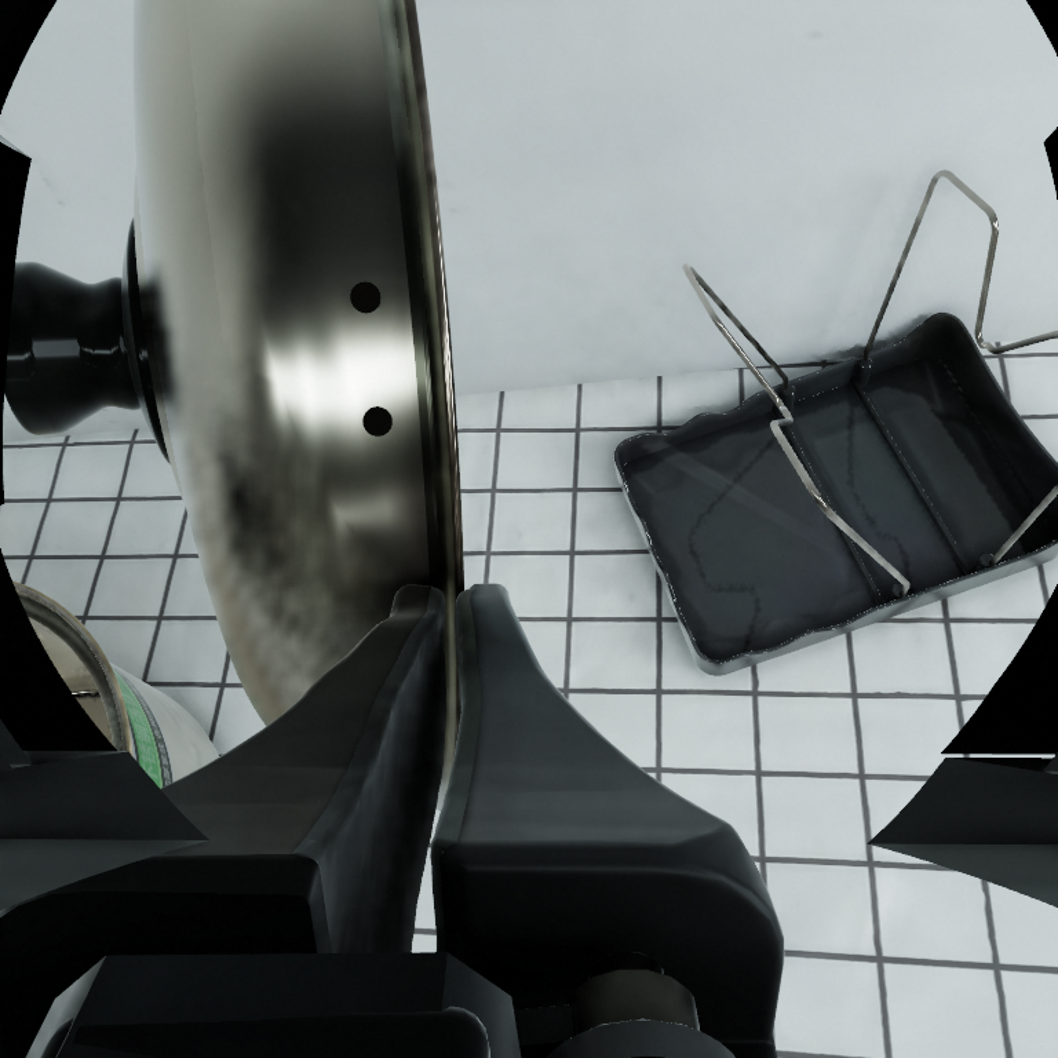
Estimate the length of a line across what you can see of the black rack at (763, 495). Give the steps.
Real size: about 20.2 cm
Edge pixels: (627, 499), (990, 367)
Size in pixels = sqrt((990 - 627)^2 + (499 - 367)^2) = 386 px
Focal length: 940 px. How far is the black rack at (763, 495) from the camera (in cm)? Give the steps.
Distance from the camera = focal length * real size / size in pixels = 940 * 20.2 / 386 = 49.2 cm
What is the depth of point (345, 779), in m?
0.079
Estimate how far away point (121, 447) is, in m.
0.599
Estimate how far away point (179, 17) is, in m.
0.124
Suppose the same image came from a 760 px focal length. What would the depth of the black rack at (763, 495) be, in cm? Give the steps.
Distance from the camera = focal length * real size / size in pixels = 760 * 20.2 / 386 = 39.8 cm
